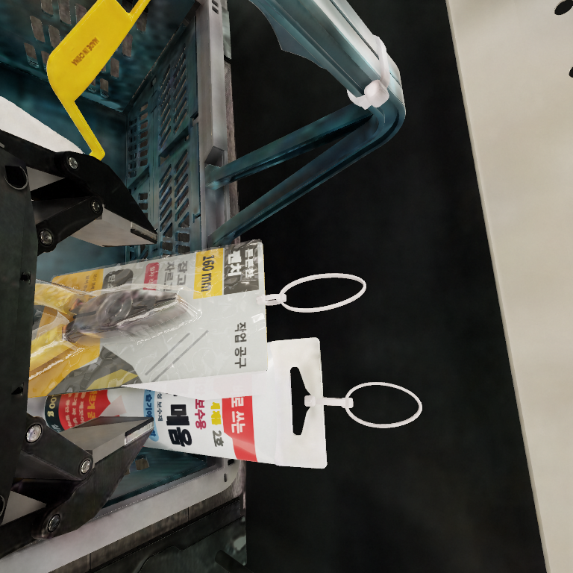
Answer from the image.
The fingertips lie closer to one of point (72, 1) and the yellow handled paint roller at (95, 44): the yellow handled paint roller at (95, 44).
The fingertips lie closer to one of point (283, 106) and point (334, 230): point (334, 230).
